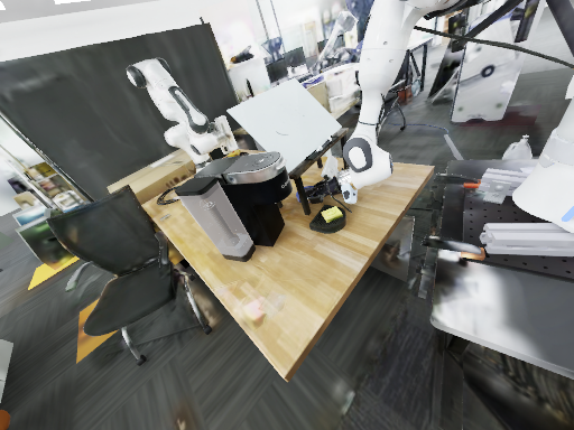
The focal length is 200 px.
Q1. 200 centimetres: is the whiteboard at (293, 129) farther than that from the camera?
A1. no

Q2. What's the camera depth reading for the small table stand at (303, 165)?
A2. 72.4 centimetres

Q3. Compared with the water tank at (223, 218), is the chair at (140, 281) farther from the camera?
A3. yes

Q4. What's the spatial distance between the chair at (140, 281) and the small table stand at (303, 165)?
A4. 121.6 centimetres

